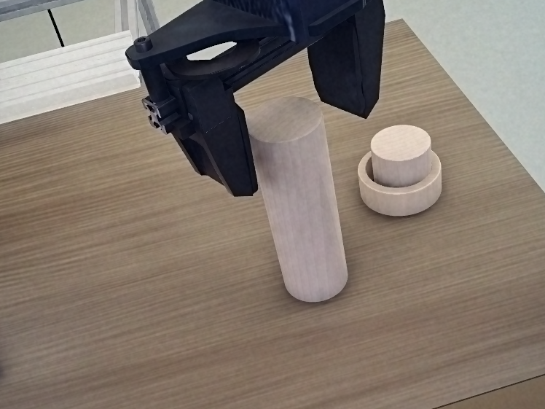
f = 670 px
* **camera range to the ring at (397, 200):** 0.327 metres
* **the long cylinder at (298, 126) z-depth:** 0.250 metres
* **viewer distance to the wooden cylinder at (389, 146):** 0.329 metres
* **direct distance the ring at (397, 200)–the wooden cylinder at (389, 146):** 0.027 metres
